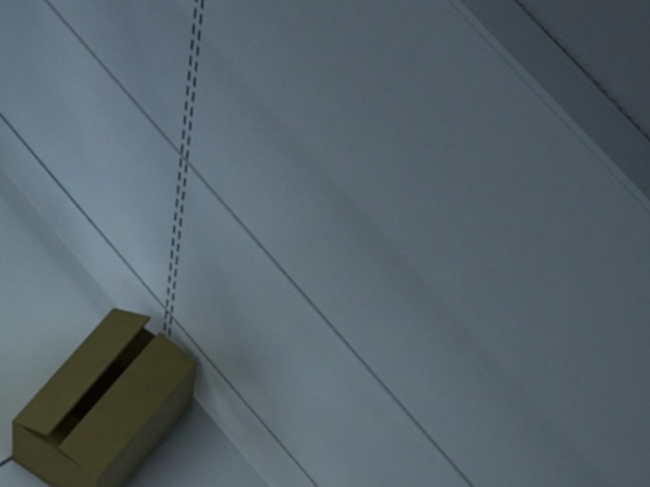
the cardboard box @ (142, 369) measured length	21 centimetres
